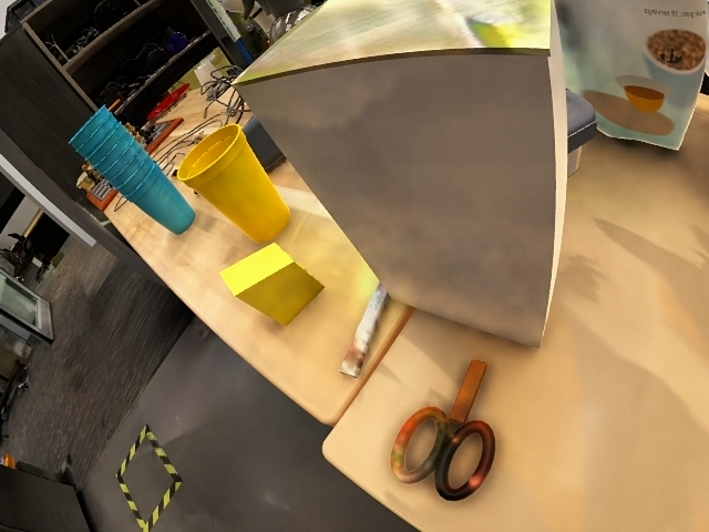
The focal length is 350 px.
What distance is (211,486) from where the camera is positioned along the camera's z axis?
1.252m

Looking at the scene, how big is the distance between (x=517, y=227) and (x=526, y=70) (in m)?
0.070

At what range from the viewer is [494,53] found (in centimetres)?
7.2

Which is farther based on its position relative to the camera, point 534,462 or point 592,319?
point 592,319

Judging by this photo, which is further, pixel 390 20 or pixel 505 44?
pixel 390 20

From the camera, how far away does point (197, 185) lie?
1.040 ft

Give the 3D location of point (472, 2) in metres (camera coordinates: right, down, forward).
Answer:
(0.042, -0.094, 0.094)

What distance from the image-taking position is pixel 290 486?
1.141m

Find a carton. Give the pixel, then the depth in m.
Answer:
[474, 156], 0.109 m

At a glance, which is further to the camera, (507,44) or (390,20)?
(390,20)

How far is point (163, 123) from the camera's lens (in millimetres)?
985

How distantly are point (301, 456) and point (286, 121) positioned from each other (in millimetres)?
1339

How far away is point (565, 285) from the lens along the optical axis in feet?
0.781

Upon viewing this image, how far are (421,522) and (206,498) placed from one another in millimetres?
1531

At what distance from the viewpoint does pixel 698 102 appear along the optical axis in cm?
25.7

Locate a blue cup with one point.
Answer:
(101, 164)

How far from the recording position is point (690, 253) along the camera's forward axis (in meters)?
0.196

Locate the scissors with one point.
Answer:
[440,454]

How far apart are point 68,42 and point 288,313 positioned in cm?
225.7

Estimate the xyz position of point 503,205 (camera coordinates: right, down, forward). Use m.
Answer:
(0.057, -0.023, 0.122)

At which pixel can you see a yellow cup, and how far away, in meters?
(227, 156), 0.308 meters
